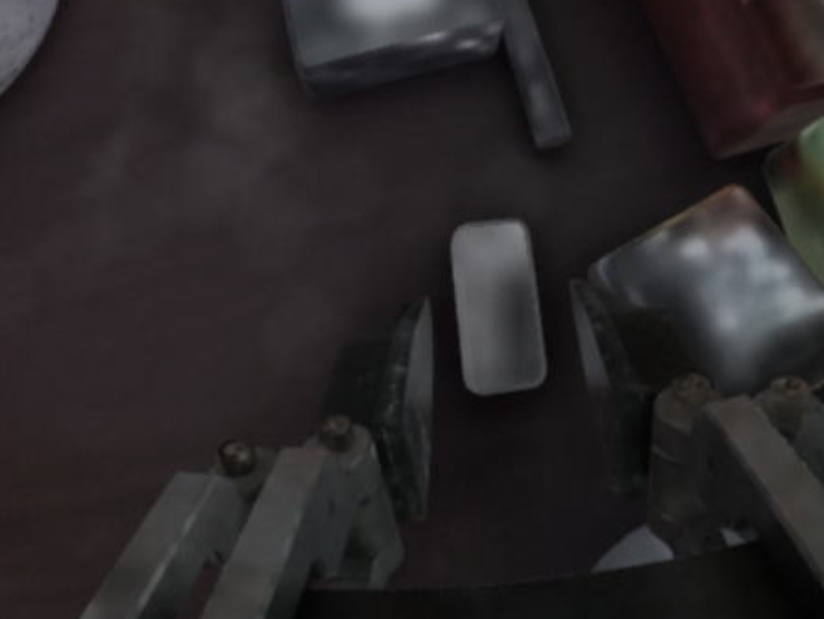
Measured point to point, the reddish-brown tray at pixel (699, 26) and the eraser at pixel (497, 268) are three inches apart.
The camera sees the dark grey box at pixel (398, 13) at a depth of six inches.
